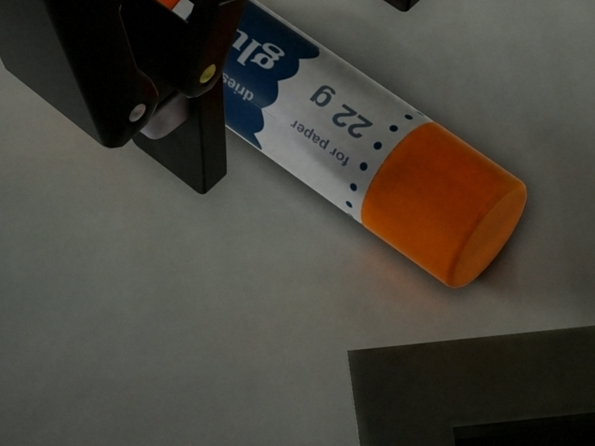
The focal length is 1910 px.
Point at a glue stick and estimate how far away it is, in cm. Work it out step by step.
Position in the image: (304, 117)
Edge pixels: (272, 159), (341, 58)
Size in the image = √((341 − 272)² + (159 − 58)²) = 122 px
Real size ≈ 2.7 cm
Depth = focal length × real size / size in the image = 1910 × 2.7 / 122 = 42.3 cm
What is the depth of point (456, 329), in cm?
40.9
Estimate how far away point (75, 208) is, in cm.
42.7
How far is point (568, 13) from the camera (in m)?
0.459
